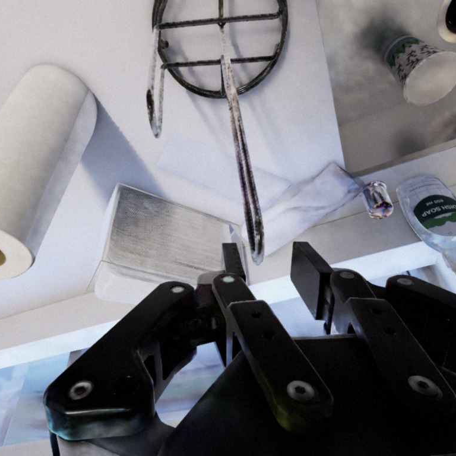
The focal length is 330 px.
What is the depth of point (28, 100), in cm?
37.6
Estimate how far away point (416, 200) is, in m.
0.584
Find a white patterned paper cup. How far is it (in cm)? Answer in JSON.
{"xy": [427, 84], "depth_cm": 58.7}
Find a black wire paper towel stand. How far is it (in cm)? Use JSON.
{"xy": [227, 81], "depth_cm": 35.5}
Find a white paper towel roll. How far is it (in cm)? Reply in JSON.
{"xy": [10, 196], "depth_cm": 28.9}
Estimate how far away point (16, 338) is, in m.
0.884
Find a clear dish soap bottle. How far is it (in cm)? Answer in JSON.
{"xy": [437, 225], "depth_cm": 54.1}
